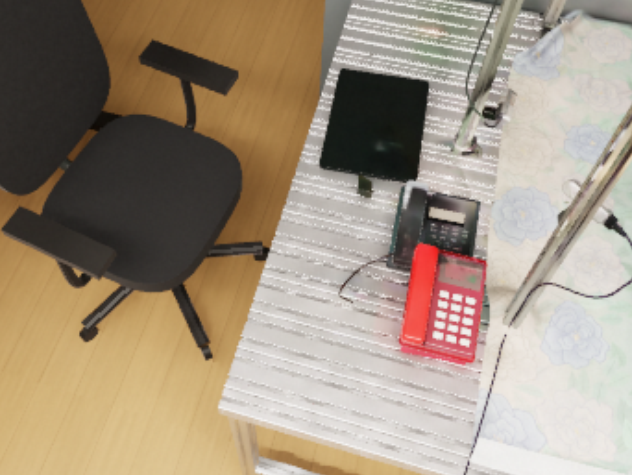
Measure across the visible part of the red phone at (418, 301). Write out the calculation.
Physical span ~ 18.9 cm
Endpoints: (411, 343), (428, 246)
Span in pixels = sqrt((428 - 411)**2 + (343 - 246)**2) = 98 px
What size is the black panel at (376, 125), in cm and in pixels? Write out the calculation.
Physical span ~ 21.9 cm
Endpoints: (328, 118), (423, 132)
Span in pixels = sqrt((423 - 328)**2 + (132 - 118)**2) = 96 px
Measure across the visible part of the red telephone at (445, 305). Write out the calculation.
Physical span ~ 20.6 cm
Endpoints: (434, 358), (457, 253)
Span in pixels = sqrt((457 - 434)**2 + (358 - 253)**2) = 107 px
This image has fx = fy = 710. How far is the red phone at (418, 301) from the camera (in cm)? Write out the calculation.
Depth = focal length * physical span / span in pixels = 710 * 18.9 / 98 = 136.9 cm
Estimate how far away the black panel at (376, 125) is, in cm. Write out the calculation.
Depth = focal length * physical span / span in pixels = 710 * 21.9 / 96 = 162.0 cm
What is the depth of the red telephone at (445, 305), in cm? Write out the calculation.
Depth = focal length * physical span / span in pixels = 710 * 20.6 / 107 = 136.7 cm
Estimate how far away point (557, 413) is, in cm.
129.4
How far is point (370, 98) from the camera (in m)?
1.687
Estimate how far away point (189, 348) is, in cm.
215.6
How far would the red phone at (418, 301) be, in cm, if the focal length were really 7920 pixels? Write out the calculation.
Depth = focal length * physical span / span in pixels = 7920 * 18.9 / 98 = 1527.4 cm
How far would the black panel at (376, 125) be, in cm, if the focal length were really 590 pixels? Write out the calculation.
Depth = focal length * physical span / span in pixels = 590 * 21.9 / 96 = 134.6 cm
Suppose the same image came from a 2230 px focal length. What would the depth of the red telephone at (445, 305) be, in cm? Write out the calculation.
Depth = focal length * physical span / span in pixels = 2230 * 20.6 / 107 = 429.3 cm
